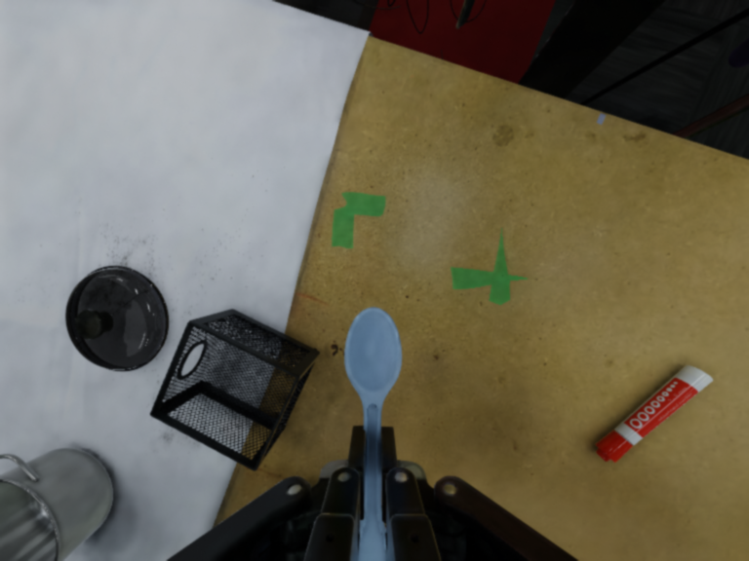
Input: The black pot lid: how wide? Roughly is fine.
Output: 0.11 metres
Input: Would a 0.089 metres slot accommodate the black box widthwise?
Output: Nope
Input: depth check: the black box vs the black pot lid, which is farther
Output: The black pot lid
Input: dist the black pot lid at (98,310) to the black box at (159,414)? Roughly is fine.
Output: 0.15 metres
